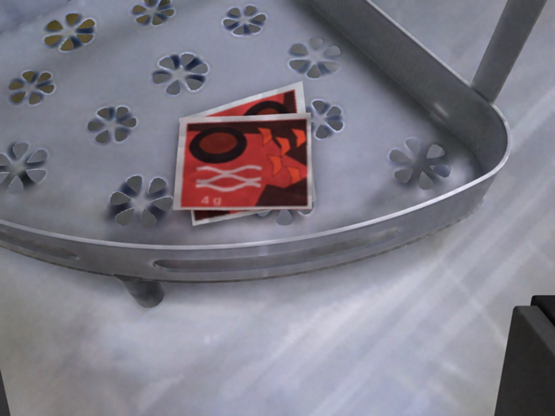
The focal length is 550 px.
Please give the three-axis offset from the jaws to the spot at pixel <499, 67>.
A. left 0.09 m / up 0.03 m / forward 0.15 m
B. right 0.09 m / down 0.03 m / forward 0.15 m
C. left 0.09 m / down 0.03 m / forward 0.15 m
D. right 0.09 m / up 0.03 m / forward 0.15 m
D
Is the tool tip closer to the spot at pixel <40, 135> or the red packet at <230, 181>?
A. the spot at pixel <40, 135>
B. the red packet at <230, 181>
B
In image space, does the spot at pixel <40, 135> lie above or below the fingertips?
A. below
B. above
B
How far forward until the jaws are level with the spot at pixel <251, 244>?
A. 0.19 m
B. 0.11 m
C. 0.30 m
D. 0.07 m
B
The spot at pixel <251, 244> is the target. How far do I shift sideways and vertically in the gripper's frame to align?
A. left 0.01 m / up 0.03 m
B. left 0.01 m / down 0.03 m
B
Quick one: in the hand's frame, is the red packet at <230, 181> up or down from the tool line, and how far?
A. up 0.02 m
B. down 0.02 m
B
